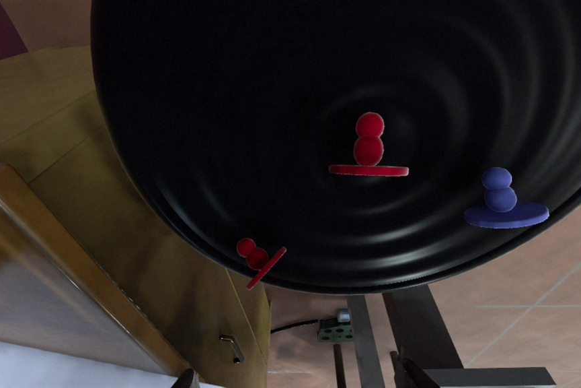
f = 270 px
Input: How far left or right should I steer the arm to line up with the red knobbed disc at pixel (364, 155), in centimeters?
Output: 3.6 to the right
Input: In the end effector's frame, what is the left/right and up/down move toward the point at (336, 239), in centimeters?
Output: 3.8 to the right / 2.4 down
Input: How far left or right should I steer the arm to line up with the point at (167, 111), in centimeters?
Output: 7.0 to the left
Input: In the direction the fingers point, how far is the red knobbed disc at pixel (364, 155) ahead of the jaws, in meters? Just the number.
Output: 0.070
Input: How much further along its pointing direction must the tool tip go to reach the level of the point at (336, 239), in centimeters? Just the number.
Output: 13.2
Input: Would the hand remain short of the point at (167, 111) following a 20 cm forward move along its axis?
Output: no
